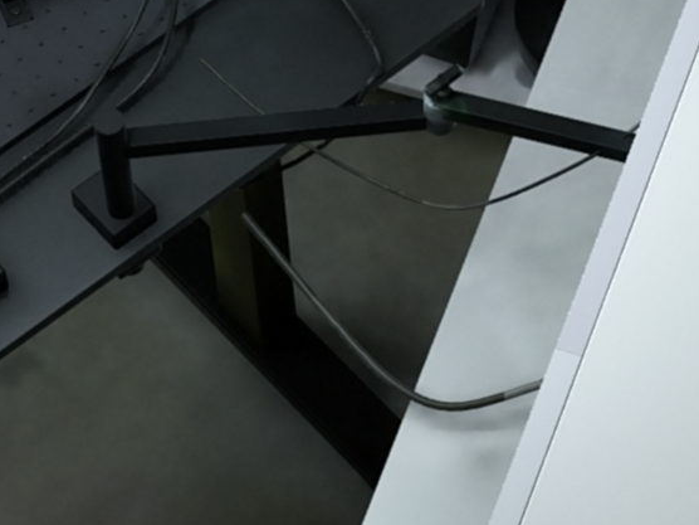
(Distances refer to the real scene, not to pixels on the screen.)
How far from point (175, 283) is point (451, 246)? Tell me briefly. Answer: ~0.32 meters
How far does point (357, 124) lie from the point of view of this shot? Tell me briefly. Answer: Looks like 4.47 meters.
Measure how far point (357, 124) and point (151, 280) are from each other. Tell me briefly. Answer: Roughly 1.23 meters.
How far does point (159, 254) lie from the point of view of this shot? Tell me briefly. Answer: Looks like 5.60 meters.
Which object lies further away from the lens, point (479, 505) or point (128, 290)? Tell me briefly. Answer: Probably point (128, 290).
